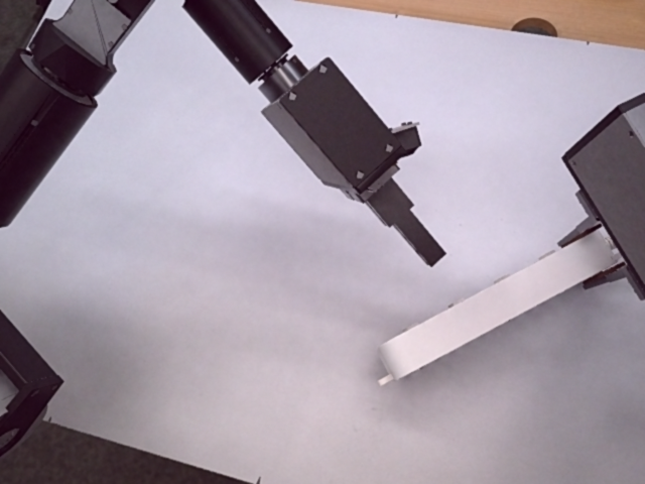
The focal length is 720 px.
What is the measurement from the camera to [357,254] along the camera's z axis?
67.3 centimetres

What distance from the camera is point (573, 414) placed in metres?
0.591

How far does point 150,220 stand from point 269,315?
16.1 centimetres

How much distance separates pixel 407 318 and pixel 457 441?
113 millimetres

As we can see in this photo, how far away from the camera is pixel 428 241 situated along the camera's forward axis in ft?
1.848

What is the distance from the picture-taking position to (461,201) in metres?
0.682

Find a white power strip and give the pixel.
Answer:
[517,290]

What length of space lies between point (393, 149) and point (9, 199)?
26.5cm

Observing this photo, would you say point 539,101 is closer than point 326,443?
No

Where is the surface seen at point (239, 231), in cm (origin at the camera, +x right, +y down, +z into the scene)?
(-8.1, -1.0, 69.9)

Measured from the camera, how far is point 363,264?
66.9 centimetres

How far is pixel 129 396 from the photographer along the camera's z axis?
645mm

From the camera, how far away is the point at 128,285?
69.0 centimetres

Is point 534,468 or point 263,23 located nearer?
point 263,23

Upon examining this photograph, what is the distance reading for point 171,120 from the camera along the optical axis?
30.06 inches

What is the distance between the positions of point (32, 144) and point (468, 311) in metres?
0.338

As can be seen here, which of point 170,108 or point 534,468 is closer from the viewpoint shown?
point 534,468

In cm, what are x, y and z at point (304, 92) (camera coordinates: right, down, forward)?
(-1.1, -9.7, 47.0)
